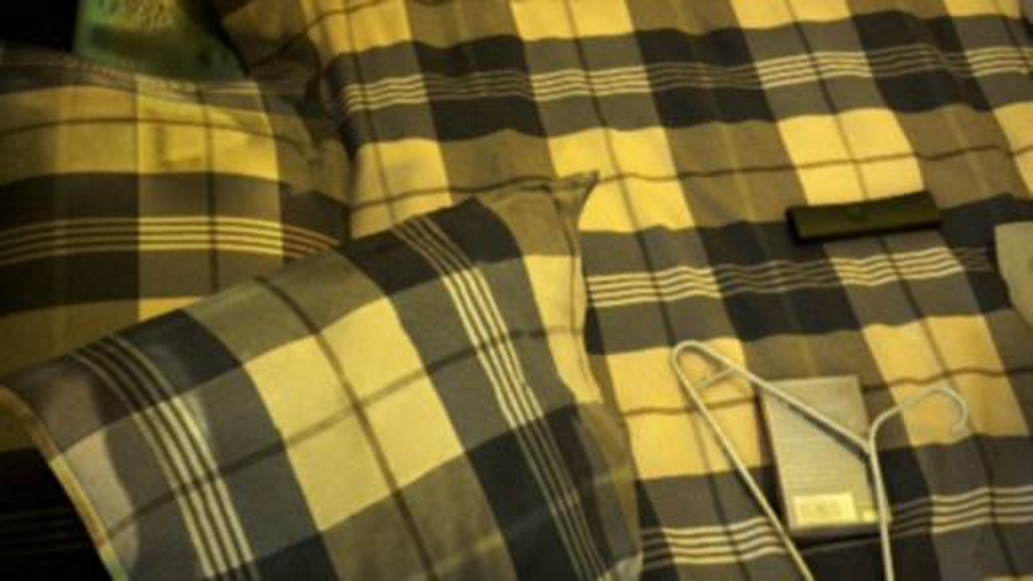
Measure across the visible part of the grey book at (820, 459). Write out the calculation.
Physical size ≈ 9.8 cm
Edge pixels: (772, 468), (865, 452)
Size in the image = √((865 − 772)² + (468 − 452)²) = 94 px
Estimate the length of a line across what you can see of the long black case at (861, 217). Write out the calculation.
Physical size ≈ 19.1 cm
Edge pixels: (789, 227), (937, 208)
Size in the image = √((937 − 789)² + (227 − 208)²) = 149 px
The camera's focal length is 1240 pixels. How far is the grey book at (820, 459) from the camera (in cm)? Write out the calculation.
Distance = focal length × physical size / size in the image = 1240 × 9.8 / 94 = 129.3 cm
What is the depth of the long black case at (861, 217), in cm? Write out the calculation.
Distance = focal length × physical size / size in the image = 1240 × 19.1 / 149 = 159.0 cm
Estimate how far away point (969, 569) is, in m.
1.268
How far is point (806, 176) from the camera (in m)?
1.544
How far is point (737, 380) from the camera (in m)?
1.384
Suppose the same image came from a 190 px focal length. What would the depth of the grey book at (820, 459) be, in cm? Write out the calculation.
Distance = focal length × physical size / size in the image = 190 × 9.8 / 94 = 19.8 cm
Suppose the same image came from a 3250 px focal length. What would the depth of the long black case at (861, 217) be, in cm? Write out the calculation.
Distance = focal length × physical size / size in the image = 3250 × 19.1 / 149 = 416.6 cm
